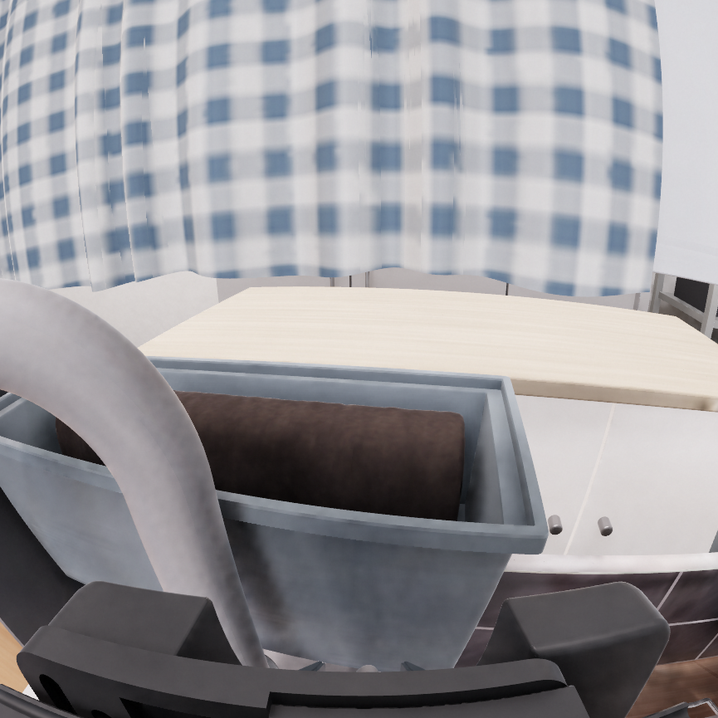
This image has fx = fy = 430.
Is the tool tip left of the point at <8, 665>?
No.
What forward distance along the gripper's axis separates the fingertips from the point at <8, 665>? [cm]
2.2
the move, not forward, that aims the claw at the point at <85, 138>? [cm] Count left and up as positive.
+9.7, +19.2
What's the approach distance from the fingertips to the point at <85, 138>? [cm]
1.8
